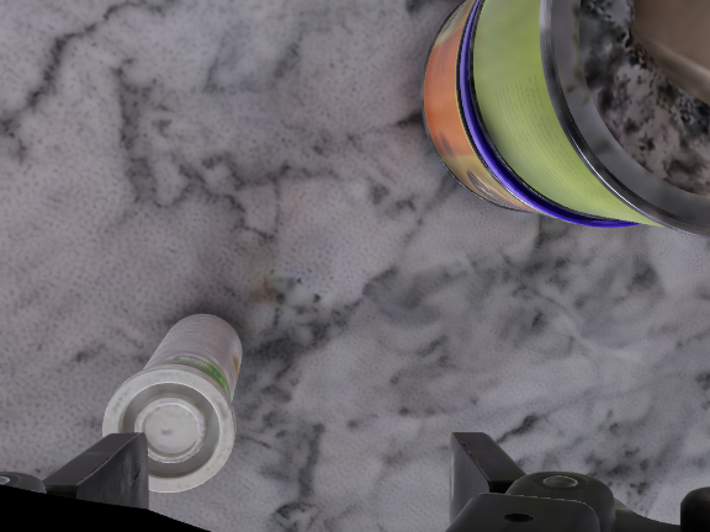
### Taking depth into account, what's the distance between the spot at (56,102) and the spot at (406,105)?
0.123 m.

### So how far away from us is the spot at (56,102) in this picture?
0.273 m.

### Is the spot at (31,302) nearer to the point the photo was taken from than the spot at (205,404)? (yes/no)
No.

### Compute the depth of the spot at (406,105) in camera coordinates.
0.283 m.

